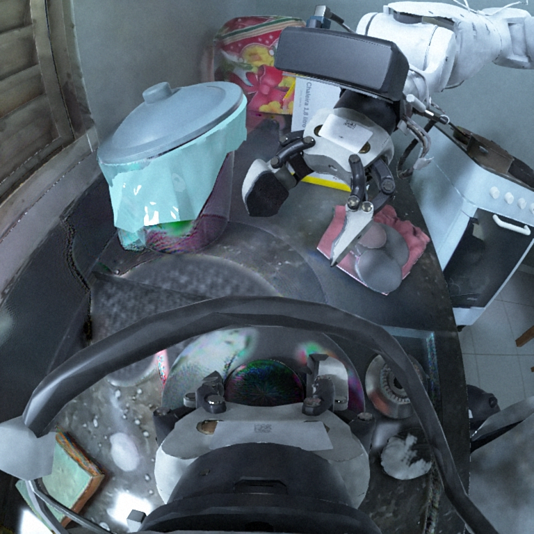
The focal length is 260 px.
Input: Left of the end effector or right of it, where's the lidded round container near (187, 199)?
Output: left
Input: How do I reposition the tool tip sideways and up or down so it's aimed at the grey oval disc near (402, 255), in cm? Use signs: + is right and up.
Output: 20.0, 11.9
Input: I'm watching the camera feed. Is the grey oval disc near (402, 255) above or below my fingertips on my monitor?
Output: above
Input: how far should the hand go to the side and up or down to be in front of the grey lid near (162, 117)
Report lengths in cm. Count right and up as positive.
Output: -10.2, 24.0
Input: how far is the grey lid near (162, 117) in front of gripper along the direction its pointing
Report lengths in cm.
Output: 1.5
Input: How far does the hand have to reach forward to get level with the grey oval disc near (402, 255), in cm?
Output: 15.6
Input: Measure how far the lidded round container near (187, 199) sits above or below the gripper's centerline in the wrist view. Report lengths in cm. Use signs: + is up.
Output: 15.9
